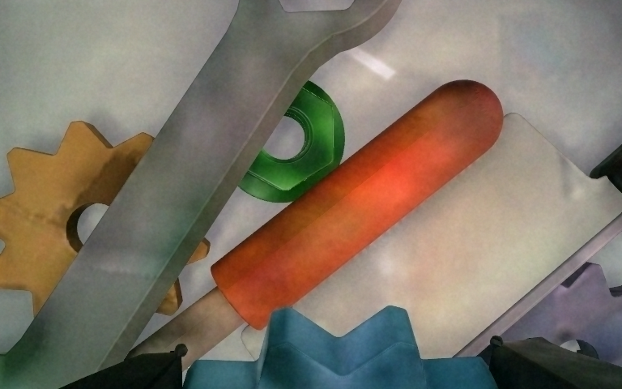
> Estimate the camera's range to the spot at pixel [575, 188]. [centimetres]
14.4 centimetres
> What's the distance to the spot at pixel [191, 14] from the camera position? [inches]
5.6 inches
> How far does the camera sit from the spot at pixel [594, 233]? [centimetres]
14.2 centimetres
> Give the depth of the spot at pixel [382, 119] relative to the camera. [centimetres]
14.8 centimetres
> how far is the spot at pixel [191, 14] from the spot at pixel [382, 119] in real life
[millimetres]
56 millimetres
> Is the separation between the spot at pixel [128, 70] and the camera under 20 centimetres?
yes
